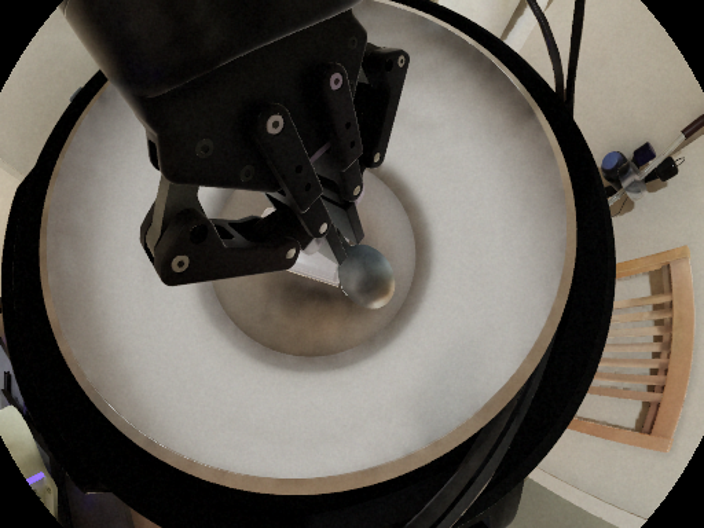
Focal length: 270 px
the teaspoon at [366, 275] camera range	176 millimeters.
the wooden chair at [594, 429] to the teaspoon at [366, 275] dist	727 millimeters.
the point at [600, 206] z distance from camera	77 millimeters.
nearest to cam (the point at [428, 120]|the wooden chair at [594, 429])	The point at [428, 120].
